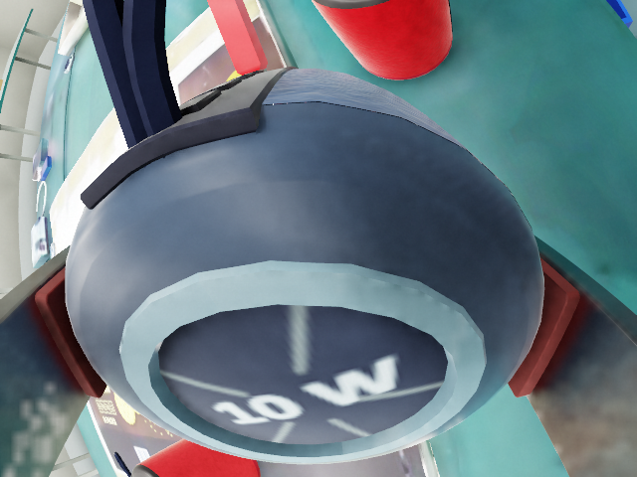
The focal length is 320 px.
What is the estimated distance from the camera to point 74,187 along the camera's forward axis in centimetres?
37.9

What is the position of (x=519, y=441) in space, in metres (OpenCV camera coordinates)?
(0.136, 0.138, 0.154)

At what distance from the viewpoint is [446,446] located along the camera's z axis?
0.177 metres

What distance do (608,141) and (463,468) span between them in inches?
9.52

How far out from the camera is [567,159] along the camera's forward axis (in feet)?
0.489

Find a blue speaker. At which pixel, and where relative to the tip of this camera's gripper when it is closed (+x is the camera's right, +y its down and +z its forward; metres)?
(213,232), offset (-0.006, -0.002, -0.053)

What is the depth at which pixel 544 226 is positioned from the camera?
0.157 metres

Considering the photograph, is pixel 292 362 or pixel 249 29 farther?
pixel 249 29

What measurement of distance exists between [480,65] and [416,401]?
0.213m

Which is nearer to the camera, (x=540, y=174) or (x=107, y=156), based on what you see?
(x=540, y=174)

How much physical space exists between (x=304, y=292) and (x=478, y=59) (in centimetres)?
22.1

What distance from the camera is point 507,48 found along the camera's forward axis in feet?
0.533

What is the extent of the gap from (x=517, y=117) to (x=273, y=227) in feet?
0.666

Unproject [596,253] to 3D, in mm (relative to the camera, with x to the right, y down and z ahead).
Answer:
(168, 9, 141)

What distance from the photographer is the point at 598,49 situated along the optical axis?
130 millimetres

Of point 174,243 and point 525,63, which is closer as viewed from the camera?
point 174,243

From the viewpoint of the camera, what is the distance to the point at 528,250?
29 millimetres

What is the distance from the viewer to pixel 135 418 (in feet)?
1.018
